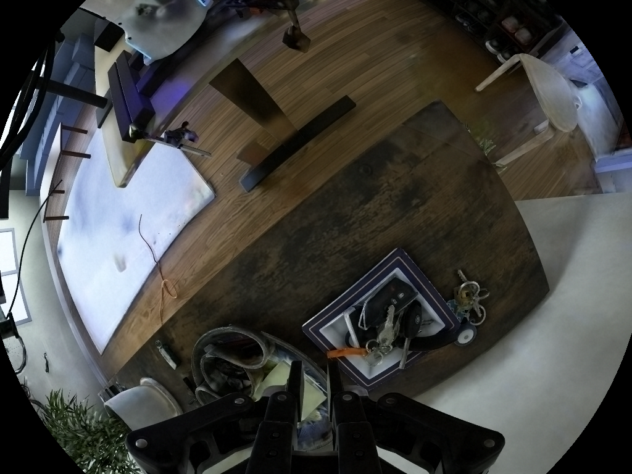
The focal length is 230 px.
[request] Tell me which way, left or right, the TCP should go for the black car key @ [416, 316]. Tell me briefly.
[reply] I'd say right.
[request] How far must the end effector travel sideways and vertically to aim directly at pixel [296, 236]? Tell me briefly.
[reply] Move 0.025 metres left and 0.096 metres up.
[request] How far does the arm still need to advance before the fingertips are even with the black car key @ [416, 316]? Tell me briefly.
[reply] 0.124 metres in the pointing direction.
[request] left/right distance from the fingertips to pixel [288, 321]
Tell me briefly.
[reply] Just about 0.040 metres left.
[request] Need the left-right offset of pixel [387, 265] wrt the fingertips. Tell me briefly.
[reply] About 0.083 metres right.
